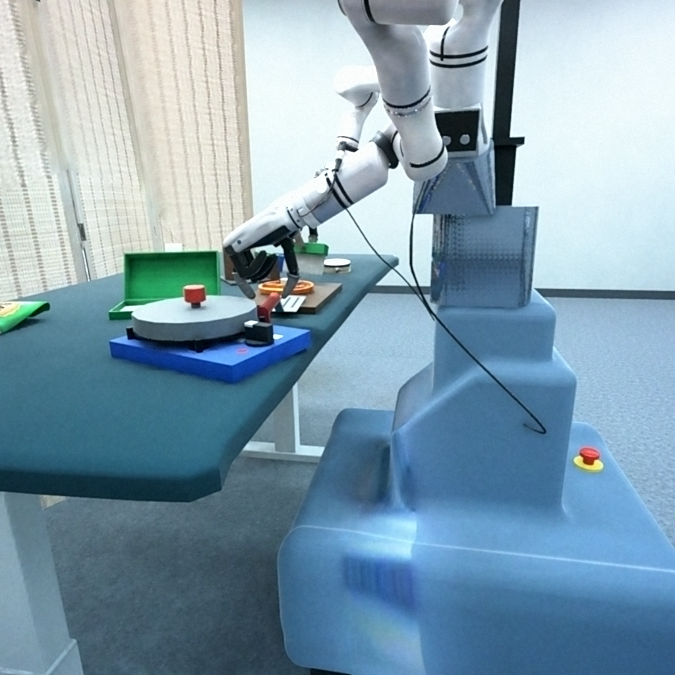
Is pixel (473, 186) further back in the scene than the stove at (258, 337)? Yes.
Camera distance of the pan lid at (165, 322)? 0.589 m.
Can you tell me whether pixel (434, 92) or pixel (313, 262) is closer to the camera? Pixel (434, 92).
